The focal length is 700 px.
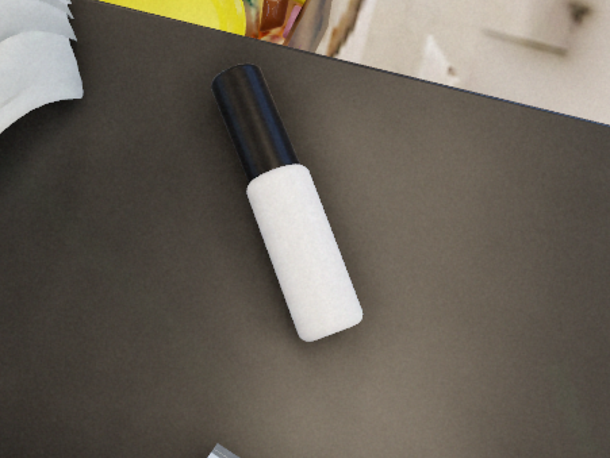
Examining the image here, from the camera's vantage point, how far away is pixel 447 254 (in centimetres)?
19.8

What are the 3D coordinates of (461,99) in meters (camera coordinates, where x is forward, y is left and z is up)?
(0.205, -0.046, 0.038)

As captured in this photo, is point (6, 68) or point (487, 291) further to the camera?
point (487, 291)

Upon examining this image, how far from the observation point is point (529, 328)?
0.195m

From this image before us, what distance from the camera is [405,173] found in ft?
0.660

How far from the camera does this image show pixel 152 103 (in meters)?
0.203

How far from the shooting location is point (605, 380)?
193 mm

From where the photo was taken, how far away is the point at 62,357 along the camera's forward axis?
19.1 cm

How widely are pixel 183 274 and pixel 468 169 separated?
8.7 centimetres

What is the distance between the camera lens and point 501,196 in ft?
0.659

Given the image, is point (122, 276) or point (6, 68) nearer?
point (6, 68)

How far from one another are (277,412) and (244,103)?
3.30 inches

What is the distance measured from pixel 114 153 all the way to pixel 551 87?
87.0cm

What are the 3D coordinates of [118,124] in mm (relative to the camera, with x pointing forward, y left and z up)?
(202, 54, 30)

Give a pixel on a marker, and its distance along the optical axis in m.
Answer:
[259,153], 0.184 m

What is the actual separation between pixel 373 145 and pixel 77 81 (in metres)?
0.087

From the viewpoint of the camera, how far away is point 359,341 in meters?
0.194
